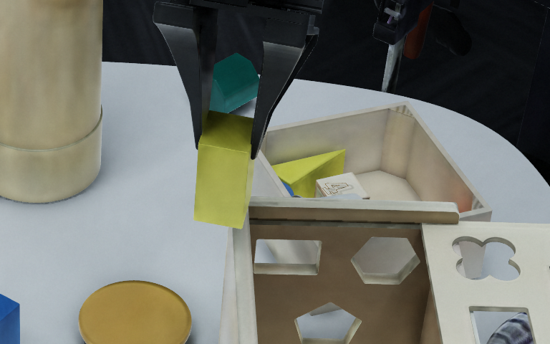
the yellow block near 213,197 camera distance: 0.97 m
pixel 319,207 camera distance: 1.04 m
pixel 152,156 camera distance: 1.29 m
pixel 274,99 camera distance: 0.92 m
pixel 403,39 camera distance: 1.36 m
